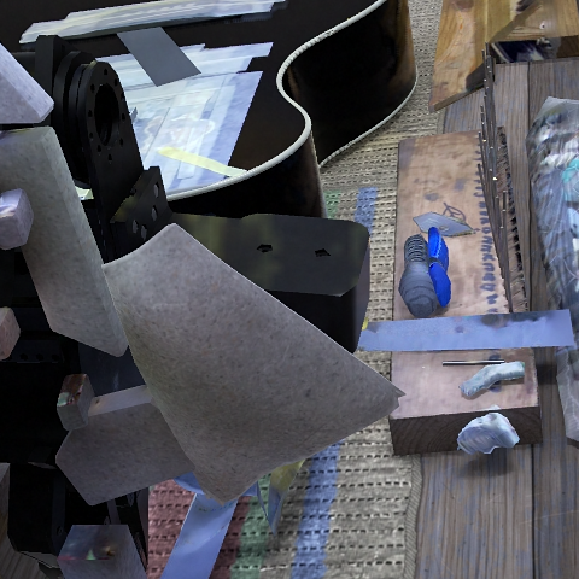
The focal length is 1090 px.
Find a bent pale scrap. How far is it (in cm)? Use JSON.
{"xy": [502, 373], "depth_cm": 51.8}
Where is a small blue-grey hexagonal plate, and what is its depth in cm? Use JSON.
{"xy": [456, 228], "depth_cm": 64.4}
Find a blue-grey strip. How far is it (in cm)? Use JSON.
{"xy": [417, 331], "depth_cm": 55.8}
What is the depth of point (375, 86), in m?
0.81
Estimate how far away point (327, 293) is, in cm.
35.0
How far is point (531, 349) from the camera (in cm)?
54.0
